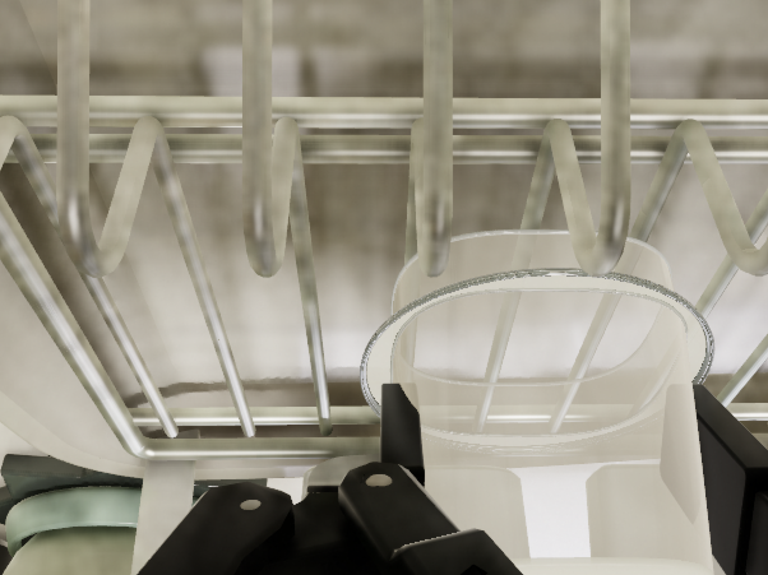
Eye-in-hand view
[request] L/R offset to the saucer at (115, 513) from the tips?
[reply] 13.8cm left.
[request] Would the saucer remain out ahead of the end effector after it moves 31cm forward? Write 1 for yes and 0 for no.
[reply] 0
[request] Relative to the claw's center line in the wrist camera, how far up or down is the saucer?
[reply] Move 10.1cm down.
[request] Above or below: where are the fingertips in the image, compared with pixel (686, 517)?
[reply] In the image, the fingertips are above pixel (686, 517).
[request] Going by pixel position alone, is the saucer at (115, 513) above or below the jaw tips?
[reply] In the photo, the saucer at (115, 513) is below the jaw tips.
